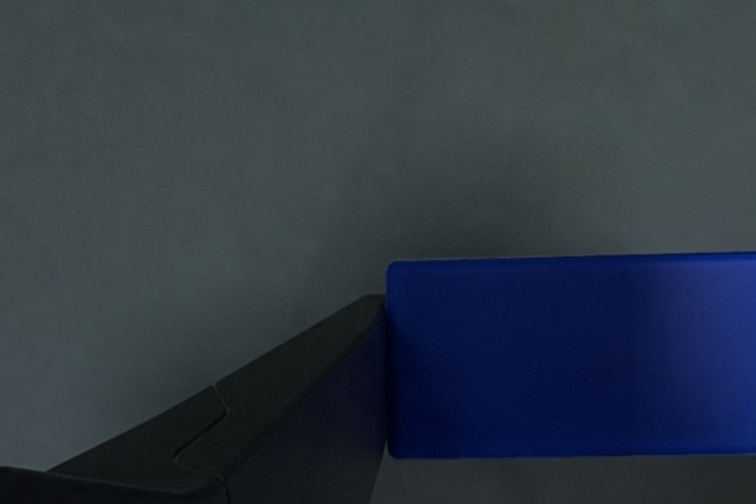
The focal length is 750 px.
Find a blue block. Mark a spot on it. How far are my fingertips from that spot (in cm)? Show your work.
Where the fingertips would meet: at (577, 326), depth ≈ 10.9 cm
Blue block: at (501, 323), depth ≈ 9.9 cm
Forward = object depth - fingertip depth = 9.9 - 10.9 = -1.0 cm
Right of the fingertips ≈ -1.1 cm
Down from the fingertips ≈ -0.2 cm
Distance = √(forward² + right² + down²) = √((-1.0)² + (-1.1)² + (-0.2)²) = 1.5 cm
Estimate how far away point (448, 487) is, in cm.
19.7
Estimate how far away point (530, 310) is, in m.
0.099
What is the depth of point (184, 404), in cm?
7.1
